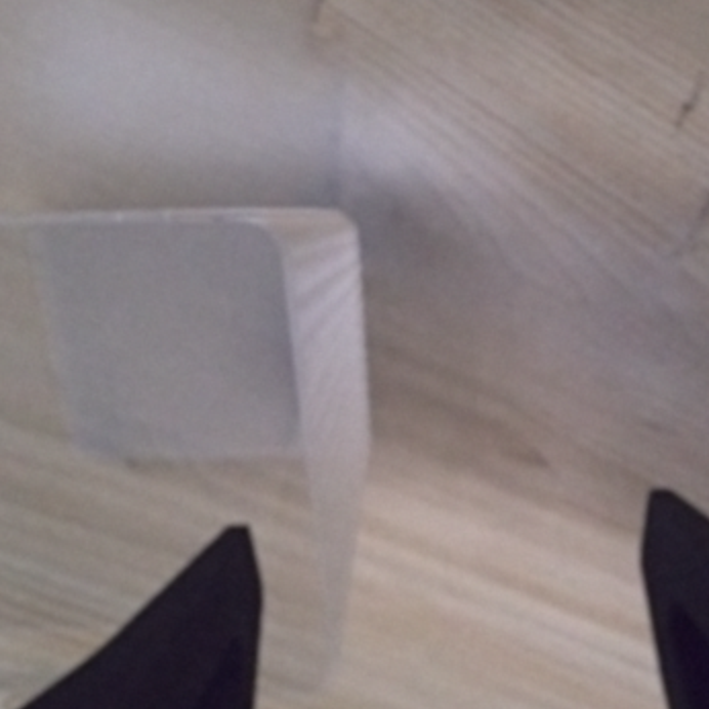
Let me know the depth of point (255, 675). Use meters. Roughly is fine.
0.11m.
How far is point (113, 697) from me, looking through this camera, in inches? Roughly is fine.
3in.
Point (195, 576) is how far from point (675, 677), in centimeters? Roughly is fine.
6cm.
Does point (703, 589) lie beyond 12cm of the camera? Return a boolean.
False
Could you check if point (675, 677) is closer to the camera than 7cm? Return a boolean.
False
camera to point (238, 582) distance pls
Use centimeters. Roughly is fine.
11cm.
